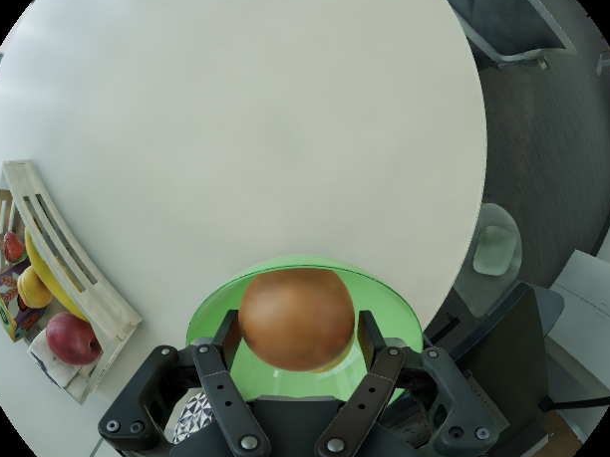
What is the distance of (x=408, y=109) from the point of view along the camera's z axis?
175 millimetres

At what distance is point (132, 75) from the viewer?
162mm

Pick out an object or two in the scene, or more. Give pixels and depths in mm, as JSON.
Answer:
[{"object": "round fruit", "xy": [297, 301], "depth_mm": 117}, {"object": "slatted tray", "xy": [116, 312], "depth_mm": 194}, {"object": "pale green rounded square", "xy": [497, 251], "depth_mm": 850}]

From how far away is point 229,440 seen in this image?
51mm

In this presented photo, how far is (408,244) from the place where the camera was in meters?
0.201

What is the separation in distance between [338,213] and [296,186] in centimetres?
4.0

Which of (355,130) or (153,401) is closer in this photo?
(153,401)

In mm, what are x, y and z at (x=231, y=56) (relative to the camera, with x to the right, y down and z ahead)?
(-62, -145, 163)

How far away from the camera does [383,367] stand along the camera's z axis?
89 millimetres

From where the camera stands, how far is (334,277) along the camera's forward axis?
0.137 m

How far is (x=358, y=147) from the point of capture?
18.3 centimetres

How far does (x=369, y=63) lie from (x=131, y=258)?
0.288m

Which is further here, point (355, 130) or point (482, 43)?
point (482, 43)

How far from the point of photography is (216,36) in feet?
0.516

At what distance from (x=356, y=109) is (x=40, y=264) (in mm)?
381

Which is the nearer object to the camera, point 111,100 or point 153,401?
point 153,401

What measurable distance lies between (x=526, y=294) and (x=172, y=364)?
0.403 m

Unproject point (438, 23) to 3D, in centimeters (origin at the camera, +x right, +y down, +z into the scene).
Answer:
(12.9, -19.9, 15.1)
